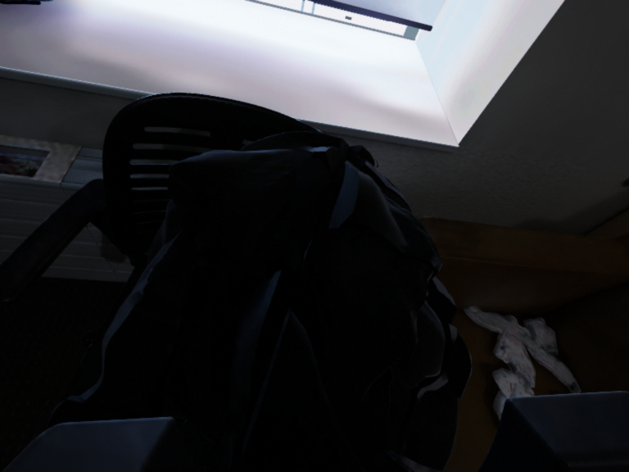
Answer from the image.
(1) From the camera's point of view, is the sock at <556, 366> or the spot at <419, 425> farther away?
Solution: The sock at <556, 366>.
(2) how far the spot at <29, 300> from the sock at <556, 366>
Solution: About 1.595 meters.
(3) Can you tell how far the spot at <544, 315> is from the camera?
Solution: About 0.938 meters.
(4) How far back is the spot at <306, 133> relative to the spot at <112, 355>, as seen by the camera?
Solution: About 0.179 meters.
